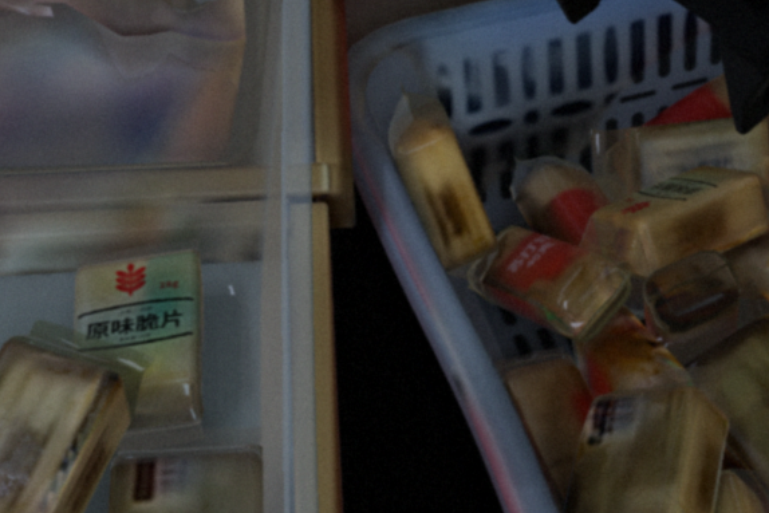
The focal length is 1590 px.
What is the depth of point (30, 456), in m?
0.50
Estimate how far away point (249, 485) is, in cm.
53.2
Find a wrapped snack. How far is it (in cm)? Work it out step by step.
Pixel: (673, 440)
Endpoints: (573, 464), (717, 490)
Span in the image = √((717 - 573)² + (490 - 464)²) = 146 px
Physical span ≈ 5.7 cm
Distance = focal length × physical span / span in the image = 1590 × 5.7 / 146 = 62.1 cm
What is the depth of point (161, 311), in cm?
57.4
